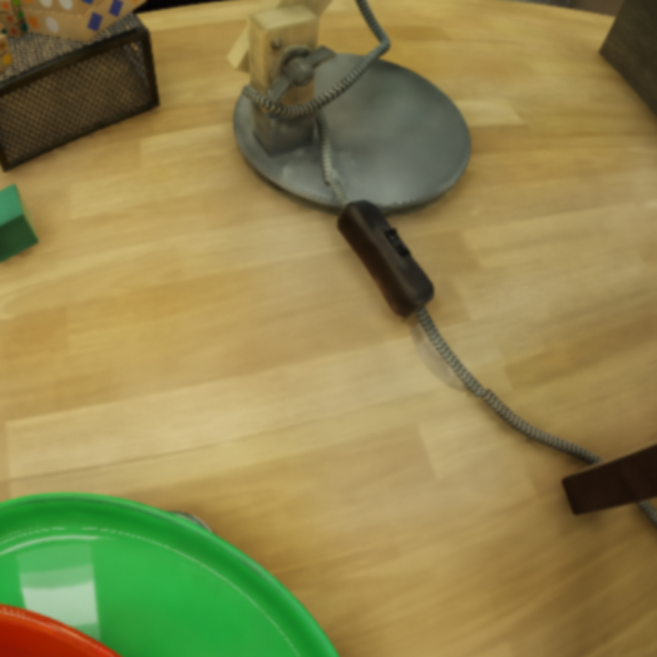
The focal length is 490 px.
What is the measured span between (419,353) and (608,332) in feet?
0.37

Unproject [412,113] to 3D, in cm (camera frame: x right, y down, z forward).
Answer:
(5.3, -13.2, 28.0)

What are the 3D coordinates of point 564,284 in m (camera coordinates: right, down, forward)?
(0.131, -0.023, 0.251)

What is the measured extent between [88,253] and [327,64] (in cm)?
19.9

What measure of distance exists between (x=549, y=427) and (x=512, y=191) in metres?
0.15

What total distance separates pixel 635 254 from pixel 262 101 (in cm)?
24.2

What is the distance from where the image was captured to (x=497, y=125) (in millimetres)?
306

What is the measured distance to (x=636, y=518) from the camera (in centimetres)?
19.6

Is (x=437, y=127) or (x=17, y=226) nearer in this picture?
(x=17, y=226)

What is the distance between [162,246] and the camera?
235mm

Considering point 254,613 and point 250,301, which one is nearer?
point 254,613

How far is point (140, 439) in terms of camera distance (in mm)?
193

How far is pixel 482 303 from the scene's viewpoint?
23.9 cm

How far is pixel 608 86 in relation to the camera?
359 mm

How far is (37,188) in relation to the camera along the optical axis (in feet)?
0.80

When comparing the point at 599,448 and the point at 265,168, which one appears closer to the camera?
the point at 599,448

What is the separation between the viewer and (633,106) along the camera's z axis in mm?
351
